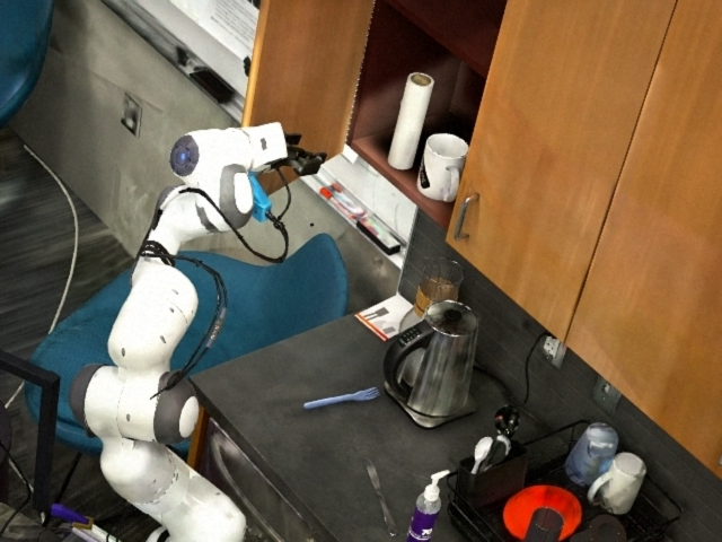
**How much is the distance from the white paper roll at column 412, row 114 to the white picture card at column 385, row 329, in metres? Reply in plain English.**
Roughly 0.67 metres in a straight line.

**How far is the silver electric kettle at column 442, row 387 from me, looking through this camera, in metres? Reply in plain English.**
Maybe 3.67 metres.

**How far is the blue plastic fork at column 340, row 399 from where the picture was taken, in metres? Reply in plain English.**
It's roughly 3.73 metres from the lens.

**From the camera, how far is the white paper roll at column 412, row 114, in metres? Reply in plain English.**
3.43 metres from the camera.

